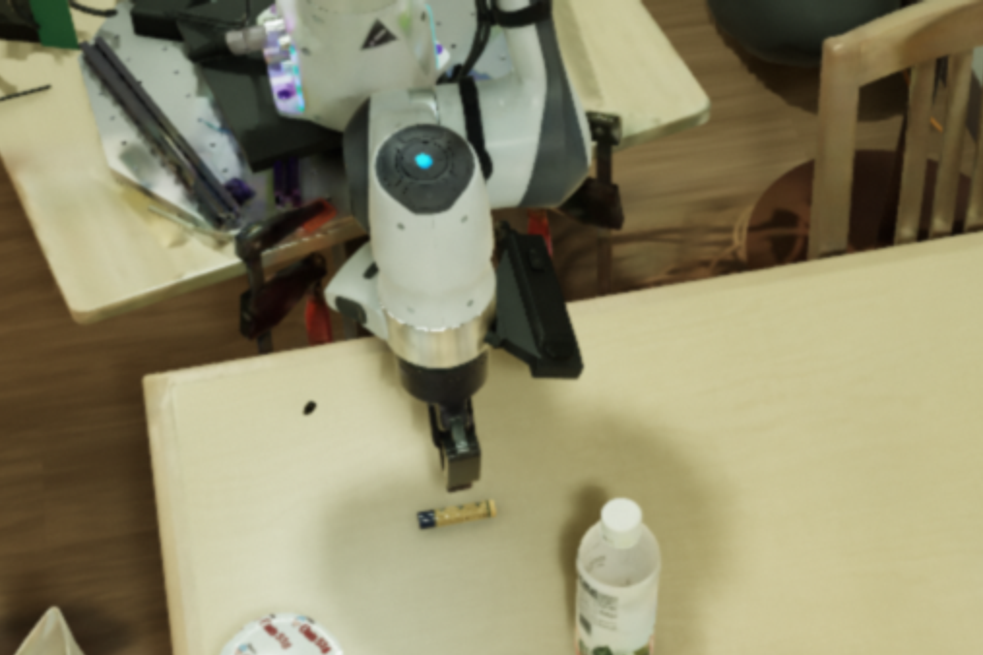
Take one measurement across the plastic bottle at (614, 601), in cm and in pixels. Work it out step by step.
True span ≈ 6.4 cm
Endpoints: (576, 601), (657, 601)
Span in pixels = 657 − 576 = 81 px
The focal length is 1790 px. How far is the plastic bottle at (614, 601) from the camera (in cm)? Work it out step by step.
Distance from the camera = focal length × true span ÷ span in pixels = 1790 × 6.4 ÷ 81 = 141.4 cm
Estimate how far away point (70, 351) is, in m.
2.677
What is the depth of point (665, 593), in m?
1.544
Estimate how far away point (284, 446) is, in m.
1.631
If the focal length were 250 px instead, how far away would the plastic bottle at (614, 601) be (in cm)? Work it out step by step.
Distance from the camera = focal length × true span ÷ span in pixels = 250 × 6.4 ÷ 81 = 19.8 cm
